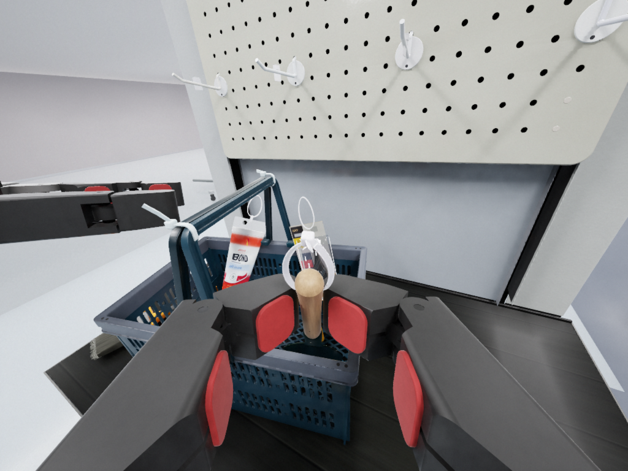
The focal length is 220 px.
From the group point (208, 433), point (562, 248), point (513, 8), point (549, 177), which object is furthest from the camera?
point (562, 248)

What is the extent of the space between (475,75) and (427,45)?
0.231 feet

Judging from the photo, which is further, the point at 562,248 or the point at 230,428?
the point at 562,248

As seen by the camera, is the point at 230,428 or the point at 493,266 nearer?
the point at 230,428

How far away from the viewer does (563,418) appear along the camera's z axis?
26.8 centimetres

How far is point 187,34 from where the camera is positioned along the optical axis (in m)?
0.462

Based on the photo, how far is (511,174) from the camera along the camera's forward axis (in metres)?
0.327

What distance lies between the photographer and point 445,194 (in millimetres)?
379

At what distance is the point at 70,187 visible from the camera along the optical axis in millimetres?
299

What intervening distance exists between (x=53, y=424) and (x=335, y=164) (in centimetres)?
148.8

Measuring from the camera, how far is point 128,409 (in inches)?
3.03

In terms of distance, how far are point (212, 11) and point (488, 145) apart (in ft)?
1.621

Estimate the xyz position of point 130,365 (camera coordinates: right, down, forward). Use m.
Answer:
(-0.077, 0.055, 0.094)

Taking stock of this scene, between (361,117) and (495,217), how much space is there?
10.60 inches

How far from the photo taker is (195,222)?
178 mm

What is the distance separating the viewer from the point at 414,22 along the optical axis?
0.277 metres

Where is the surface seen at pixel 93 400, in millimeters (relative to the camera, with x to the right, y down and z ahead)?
(-319, 239, 323)
